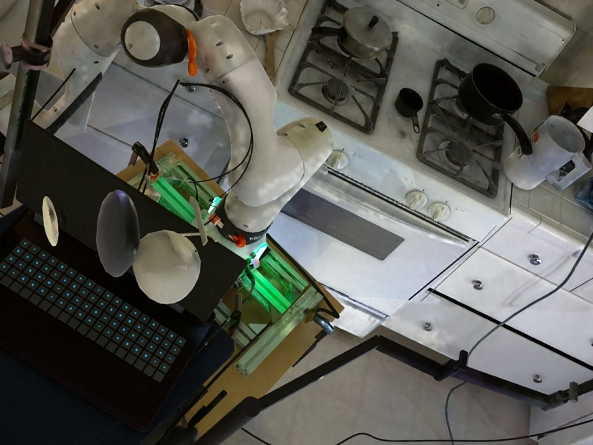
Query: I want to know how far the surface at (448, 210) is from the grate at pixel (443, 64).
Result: 0.53 m
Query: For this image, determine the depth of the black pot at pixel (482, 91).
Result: 2.21 m
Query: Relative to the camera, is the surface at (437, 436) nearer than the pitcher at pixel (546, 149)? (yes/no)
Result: no
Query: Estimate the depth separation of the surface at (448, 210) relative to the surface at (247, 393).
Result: 0.47 m
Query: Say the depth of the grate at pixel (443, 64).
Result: 2.25 m
